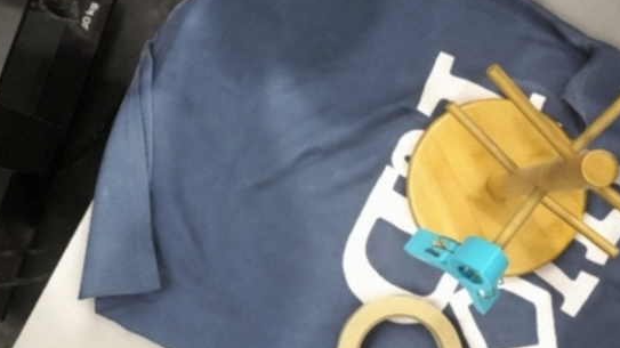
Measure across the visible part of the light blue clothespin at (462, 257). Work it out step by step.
Actual size ≈ 6.4 cm
Endpoints: (431, 231), (497, 286)
Size in pixels = √((497 − 431)² + (286 − 231)²) = 86 px
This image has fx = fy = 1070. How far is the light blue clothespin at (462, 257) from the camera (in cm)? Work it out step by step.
Depth = focal length × actual size / size in pixels = 1070 × 6.4 / 86 = 79.6 cm
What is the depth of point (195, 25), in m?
1.030
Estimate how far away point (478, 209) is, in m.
0.981
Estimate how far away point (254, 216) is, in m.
1.002
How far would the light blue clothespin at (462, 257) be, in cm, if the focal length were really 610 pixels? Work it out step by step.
Depth = focal length × actual size / size in pixels = 610 × 6.4 / 86 = 45.4 cm
